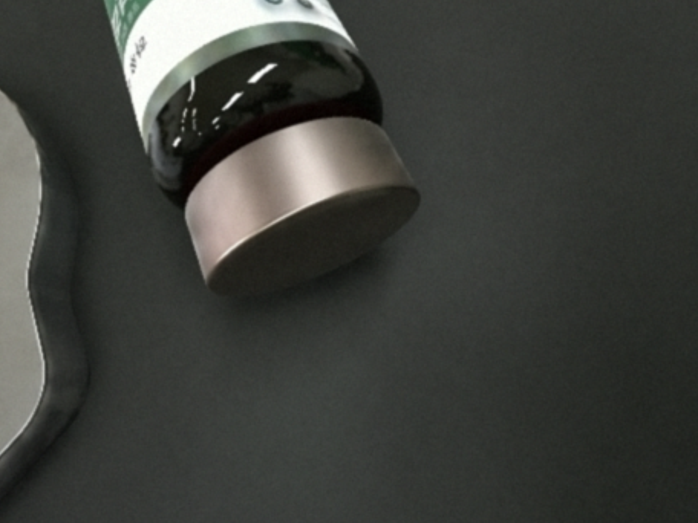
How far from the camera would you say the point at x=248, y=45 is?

7.2 cm

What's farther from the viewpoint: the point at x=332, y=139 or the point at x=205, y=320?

the point at x=205, y=320

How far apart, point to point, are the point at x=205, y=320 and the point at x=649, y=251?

14.1 cm

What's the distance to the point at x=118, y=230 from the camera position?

12.7 cm

